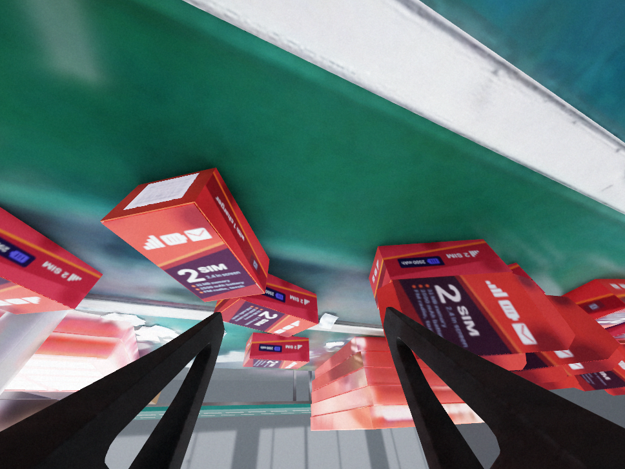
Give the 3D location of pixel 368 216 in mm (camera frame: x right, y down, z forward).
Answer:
(66, -21, 229)

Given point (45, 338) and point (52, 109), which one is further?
point (45, 338)

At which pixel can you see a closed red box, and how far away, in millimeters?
[225, 250], 179 millimeters

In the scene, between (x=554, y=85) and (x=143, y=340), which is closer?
(x=554, y=85)

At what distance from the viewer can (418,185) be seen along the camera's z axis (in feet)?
0.665

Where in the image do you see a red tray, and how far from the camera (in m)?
[373,375], 0.453 m

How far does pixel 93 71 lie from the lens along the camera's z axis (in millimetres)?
127

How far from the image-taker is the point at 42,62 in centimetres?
12.2

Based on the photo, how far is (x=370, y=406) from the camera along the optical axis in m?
0.408

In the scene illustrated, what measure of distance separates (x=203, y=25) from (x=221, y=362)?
79.2 centimetres

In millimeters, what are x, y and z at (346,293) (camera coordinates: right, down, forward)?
(62, 109, 361)

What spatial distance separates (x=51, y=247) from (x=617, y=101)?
557 mm

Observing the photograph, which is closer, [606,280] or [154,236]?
[154,236]

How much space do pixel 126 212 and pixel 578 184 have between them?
41.5 cm

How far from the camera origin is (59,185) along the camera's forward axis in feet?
0.596

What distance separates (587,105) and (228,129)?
274 millimetres

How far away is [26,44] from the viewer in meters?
0.116

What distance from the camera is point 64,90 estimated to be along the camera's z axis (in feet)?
0.436

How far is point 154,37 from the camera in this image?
11.8cm
